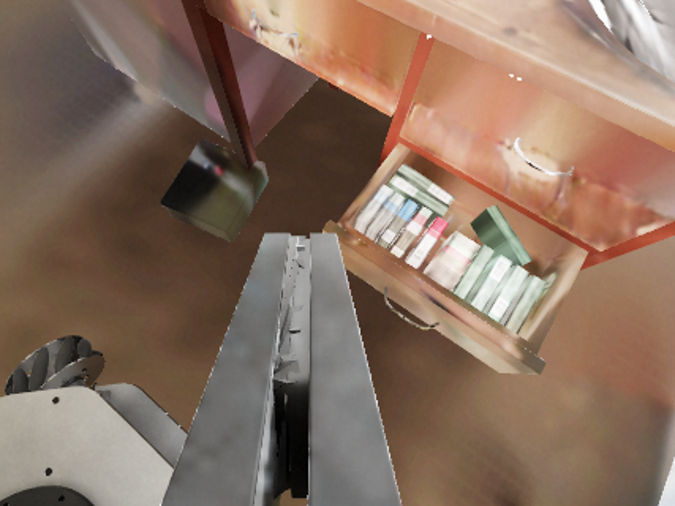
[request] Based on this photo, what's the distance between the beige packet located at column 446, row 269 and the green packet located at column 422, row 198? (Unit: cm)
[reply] 11.2 cm
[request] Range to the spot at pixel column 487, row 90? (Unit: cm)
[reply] 37.8 cm
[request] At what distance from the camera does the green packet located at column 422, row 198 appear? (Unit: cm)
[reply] 52.3 cm
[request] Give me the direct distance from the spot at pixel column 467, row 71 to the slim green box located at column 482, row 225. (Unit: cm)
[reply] 24.1 cm
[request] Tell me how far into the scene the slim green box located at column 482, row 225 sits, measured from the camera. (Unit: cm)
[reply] 54.4 cm
